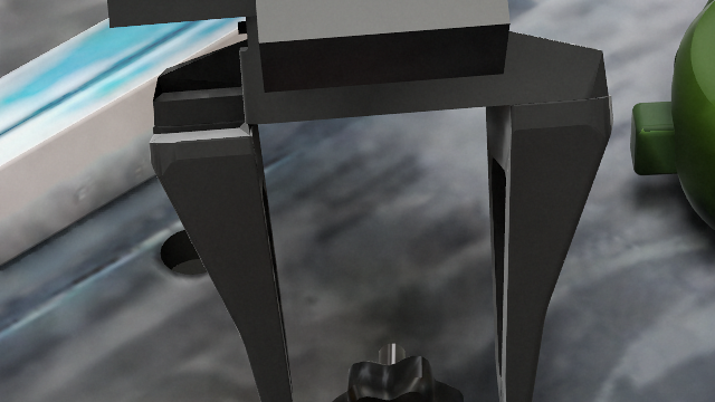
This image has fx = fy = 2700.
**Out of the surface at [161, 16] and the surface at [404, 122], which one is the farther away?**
The surface at [404, 122]

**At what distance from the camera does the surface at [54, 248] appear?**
63.1 cm

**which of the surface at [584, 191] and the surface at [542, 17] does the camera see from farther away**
The surface at [542, 17]

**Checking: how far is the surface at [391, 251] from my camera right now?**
62.5 cm

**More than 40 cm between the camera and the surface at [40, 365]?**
Yes

